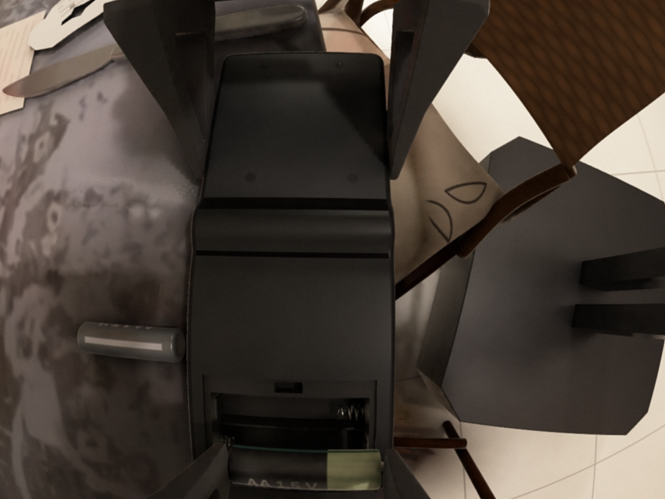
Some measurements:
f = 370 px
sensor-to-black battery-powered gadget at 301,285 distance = 12.9 centimeters
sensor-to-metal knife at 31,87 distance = 16.0 centimeters
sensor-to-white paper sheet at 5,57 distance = 16.5 centimeters
